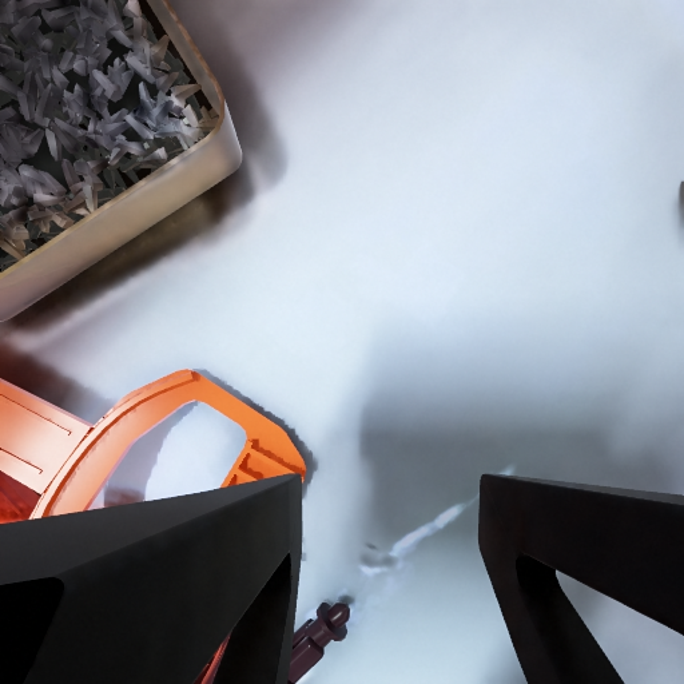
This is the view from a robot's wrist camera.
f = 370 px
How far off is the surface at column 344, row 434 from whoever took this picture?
Roughly 110 millimetres
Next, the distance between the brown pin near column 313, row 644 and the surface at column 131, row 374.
Roughly 96 millimetres
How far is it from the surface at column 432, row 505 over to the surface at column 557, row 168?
Roughly 104 millimetres
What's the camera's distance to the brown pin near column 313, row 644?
Roughly 109 millimetres
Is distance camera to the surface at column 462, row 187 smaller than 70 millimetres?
No
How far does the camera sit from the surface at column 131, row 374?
Roughly 107 millimetres
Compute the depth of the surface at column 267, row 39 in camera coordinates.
Roughly 98 millimetres
